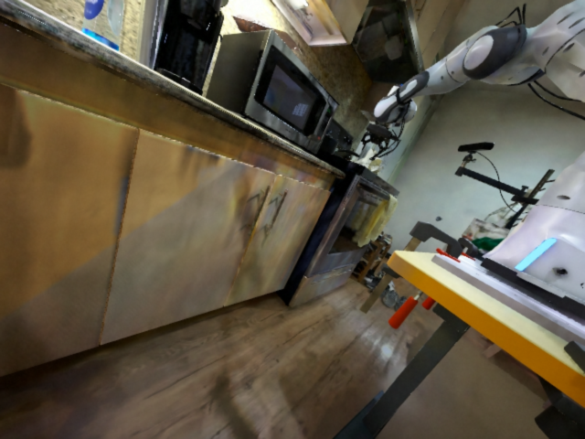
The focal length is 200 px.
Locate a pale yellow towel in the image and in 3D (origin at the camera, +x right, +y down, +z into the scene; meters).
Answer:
(377, 218), at (0.557, -0.009, 1.294)

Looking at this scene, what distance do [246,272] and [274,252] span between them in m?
0.159

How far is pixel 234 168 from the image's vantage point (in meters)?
0.597

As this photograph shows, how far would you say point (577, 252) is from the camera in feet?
1.082

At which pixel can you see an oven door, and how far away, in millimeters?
(351, 223), 1142 millimeters

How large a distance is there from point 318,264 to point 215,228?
2.153 feet

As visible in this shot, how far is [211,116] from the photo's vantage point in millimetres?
464

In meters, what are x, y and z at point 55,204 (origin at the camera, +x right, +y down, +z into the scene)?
(-0.462, -0.029, 0.383)

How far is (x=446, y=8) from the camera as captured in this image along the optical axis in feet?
4.519

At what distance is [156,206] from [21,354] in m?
0.462

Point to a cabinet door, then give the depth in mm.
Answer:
(206,193), 576 mm

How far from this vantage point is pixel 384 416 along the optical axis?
671 millimetres

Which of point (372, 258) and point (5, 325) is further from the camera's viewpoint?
point (372, 258)

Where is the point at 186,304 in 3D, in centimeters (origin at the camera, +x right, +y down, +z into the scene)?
(-39.8, 31.6, 73.5)

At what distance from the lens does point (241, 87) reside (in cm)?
70.6

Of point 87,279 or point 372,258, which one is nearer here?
point 87,279

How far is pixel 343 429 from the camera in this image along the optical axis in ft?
2.206

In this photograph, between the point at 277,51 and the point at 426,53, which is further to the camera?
the point at 426,53

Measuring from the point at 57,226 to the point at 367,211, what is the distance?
1.261m

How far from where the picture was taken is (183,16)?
0.561 m
